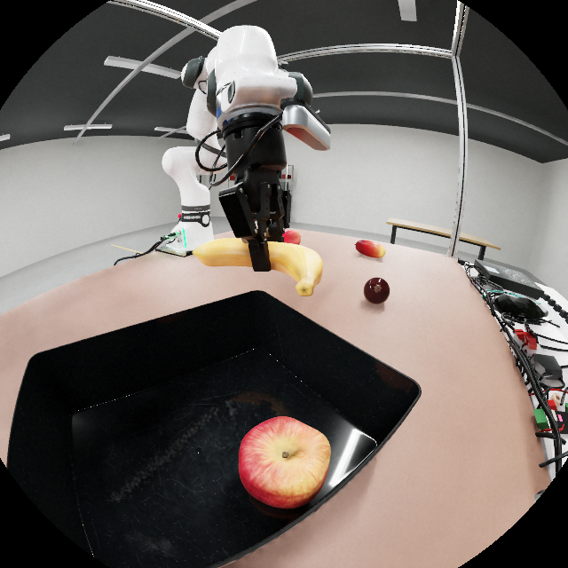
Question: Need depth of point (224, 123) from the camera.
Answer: 23.1 cm

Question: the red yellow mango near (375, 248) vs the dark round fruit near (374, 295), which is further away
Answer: the red yellow mango

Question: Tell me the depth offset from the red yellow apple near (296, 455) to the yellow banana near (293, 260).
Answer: 11.5 cm

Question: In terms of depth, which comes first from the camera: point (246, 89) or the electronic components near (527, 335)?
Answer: point (246, 89)

